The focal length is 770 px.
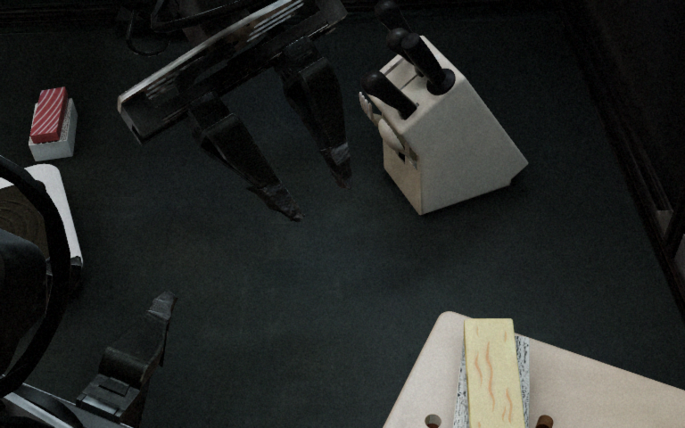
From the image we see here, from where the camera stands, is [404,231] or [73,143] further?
[73,143]

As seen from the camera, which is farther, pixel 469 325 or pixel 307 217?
pixel 307 217

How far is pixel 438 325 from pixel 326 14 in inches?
7.93

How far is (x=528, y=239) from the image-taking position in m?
0.641

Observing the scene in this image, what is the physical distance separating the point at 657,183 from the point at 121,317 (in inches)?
18.04

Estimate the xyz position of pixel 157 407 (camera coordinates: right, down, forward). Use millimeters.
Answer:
(-130, 136, 539)

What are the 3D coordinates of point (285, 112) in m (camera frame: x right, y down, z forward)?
(-0.058, -0.103, 0.782)

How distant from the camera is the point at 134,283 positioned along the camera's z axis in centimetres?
62.3

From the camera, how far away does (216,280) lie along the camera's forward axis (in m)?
0.622

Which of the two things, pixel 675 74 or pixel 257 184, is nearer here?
pixel 257 184

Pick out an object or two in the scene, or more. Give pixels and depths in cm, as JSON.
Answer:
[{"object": "toy paring knife", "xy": [393, 96], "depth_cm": 56.7}, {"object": "toy omelette slice", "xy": [500, 356], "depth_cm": 38.5}, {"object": "toy sushi", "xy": [63, 144], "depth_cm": 73.2}, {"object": "toy salmon slice", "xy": [48, 116], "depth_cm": 73.7}]

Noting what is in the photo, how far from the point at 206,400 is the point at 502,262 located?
258mm

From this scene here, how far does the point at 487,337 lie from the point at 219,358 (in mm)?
243

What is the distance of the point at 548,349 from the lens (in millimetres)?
428

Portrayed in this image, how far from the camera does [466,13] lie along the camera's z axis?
91.0cm

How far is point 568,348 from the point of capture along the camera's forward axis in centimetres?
56.1

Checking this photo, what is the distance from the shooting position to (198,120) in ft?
1.466

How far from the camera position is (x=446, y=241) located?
643 millimetres
